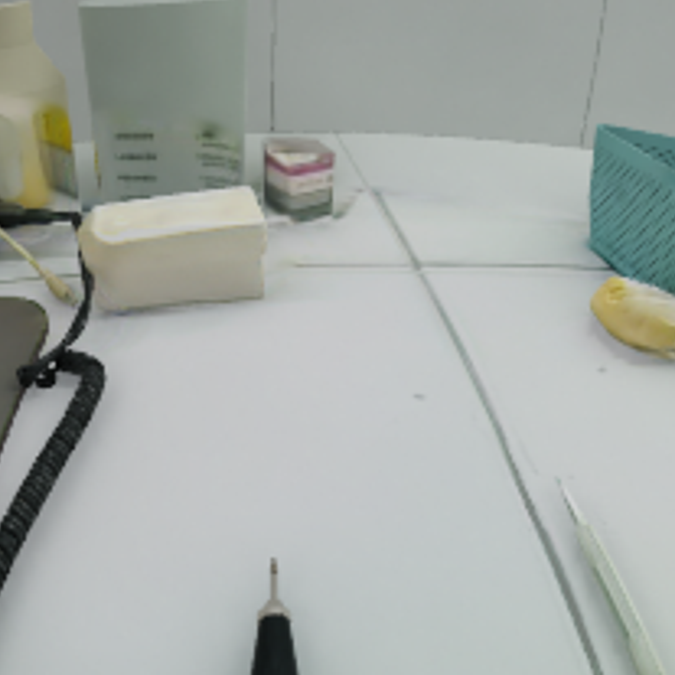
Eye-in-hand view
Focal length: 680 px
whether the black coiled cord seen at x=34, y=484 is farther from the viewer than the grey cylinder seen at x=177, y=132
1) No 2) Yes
1) No
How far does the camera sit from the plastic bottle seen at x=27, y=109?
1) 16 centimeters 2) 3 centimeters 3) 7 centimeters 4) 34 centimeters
4) 34 centimeters
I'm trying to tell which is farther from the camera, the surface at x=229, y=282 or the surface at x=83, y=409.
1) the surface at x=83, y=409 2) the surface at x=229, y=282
2) the surface at x=229, y=282
